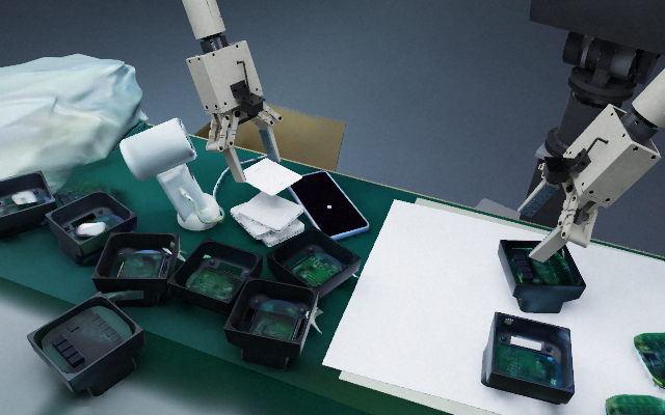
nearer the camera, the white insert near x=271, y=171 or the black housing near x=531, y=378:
black housing
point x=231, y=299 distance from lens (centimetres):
67.3
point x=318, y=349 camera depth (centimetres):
68.4
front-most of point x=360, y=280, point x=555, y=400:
point x=555, y=400
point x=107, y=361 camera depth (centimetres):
60.8
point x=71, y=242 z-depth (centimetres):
75.4
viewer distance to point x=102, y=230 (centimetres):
78.9
